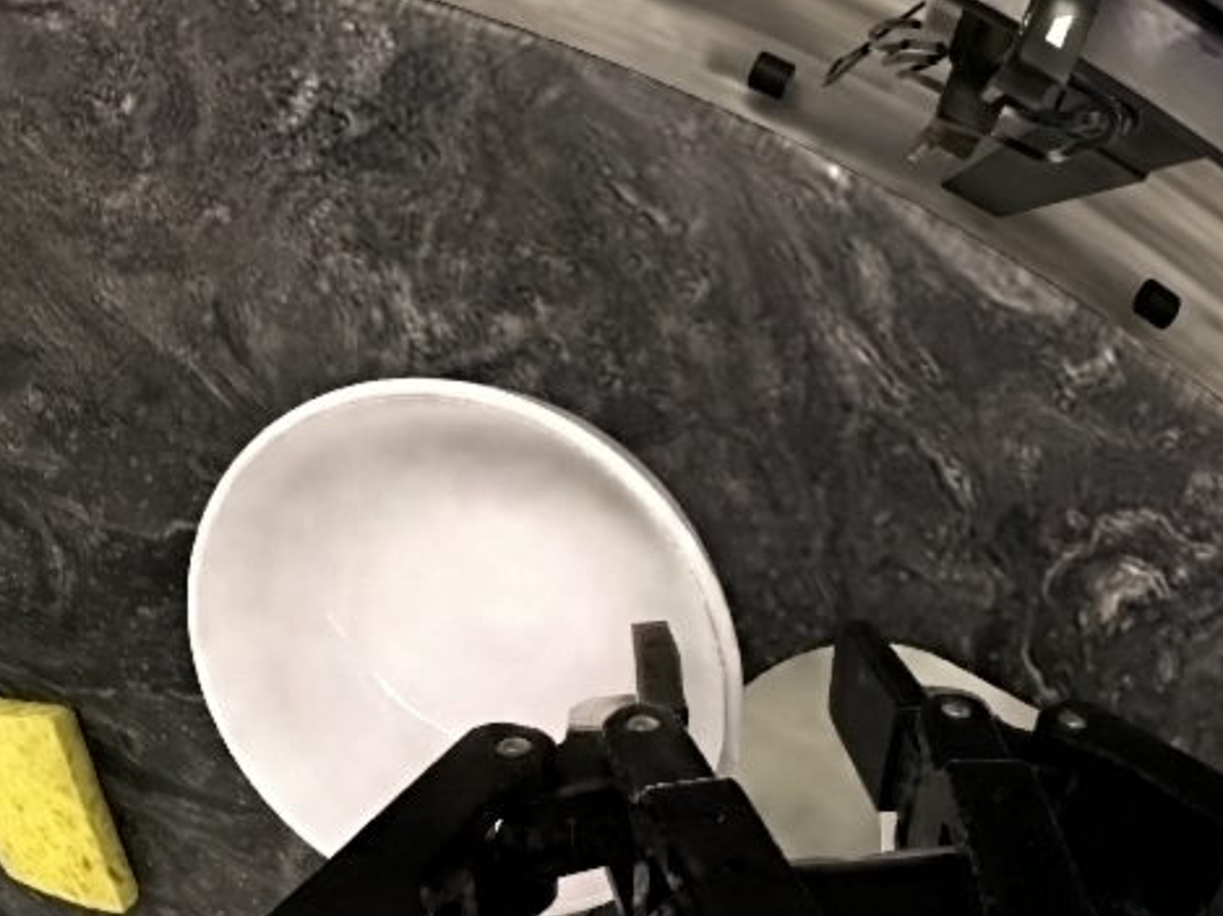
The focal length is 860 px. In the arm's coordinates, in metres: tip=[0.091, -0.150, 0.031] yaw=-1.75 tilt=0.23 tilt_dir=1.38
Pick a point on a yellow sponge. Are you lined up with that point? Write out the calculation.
Yellow sponge: at (16, 771)
Going straight down, the gripper lands at: (757, 606)
Gap right in the image ≈ -0.248 m
Gap up in the image ≈ -0.083 m
Image right, in the arm's axes = (cos(yaw), sin(yaw)) = (cos(-1.75), sin(-1.75)) = (-0.178, -0.984)
Image up, in the arm's axes = (-sin(yaw), cos(yaw)) = (0.984, -0.178)
Move = gap right · image right + gap up · image up = -0.248 · (-0.178, -0.984) + (-0.083) · (0.984, -0.178) = (-0.038, 0.259) m
Goal = tip + move = (0.091, -0.150) + (-0.038, 0.259) = (0.053, 0.109) m
Distance to move = √((-0.038)² + 0.259²) = 0.262 m
Lined up (within 0.02 m)? 0.262 ≥ 0.02, so no
